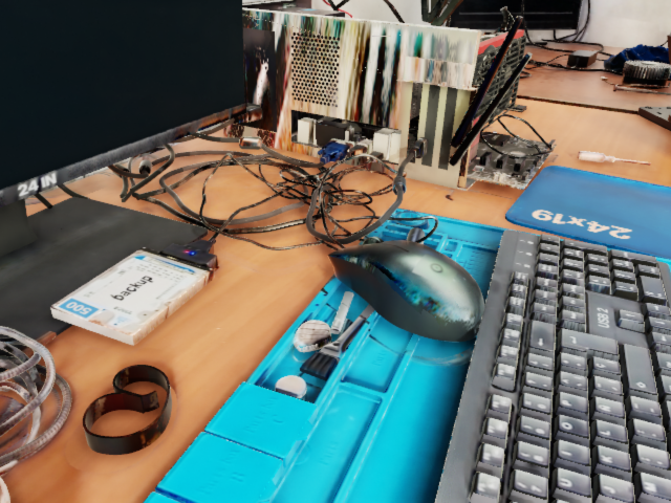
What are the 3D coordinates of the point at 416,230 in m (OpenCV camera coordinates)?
(0.074, -0.020, 0.512)

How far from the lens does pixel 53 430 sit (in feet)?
1.036

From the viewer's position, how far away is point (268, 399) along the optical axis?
0.326m

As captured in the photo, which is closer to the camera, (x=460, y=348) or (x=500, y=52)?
(x=460, y=348)

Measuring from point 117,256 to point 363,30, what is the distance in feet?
1.203

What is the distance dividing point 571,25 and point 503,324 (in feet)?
5.121

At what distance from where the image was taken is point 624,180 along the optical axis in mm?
679

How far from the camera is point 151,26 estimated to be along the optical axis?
0.485 meters

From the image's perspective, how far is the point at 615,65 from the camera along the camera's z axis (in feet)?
4.164

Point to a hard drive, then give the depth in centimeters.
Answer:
(152, 279), 44.0 centimeters

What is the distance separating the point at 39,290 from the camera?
435mm

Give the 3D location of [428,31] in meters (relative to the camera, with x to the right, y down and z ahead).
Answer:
(0.099, -0.234, 0.598)

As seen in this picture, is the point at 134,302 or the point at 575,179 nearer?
the point at 134,302

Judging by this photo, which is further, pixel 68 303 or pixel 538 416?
pixel 68 303

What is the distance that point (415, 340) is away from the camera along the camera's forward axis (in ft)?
1.288

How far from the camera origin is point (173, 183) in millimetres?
625

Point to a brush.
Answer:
(337, 349)

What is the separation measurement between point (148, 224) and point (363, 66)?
30.5 centimetres

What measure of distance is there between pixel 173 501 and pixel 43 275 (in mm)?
267
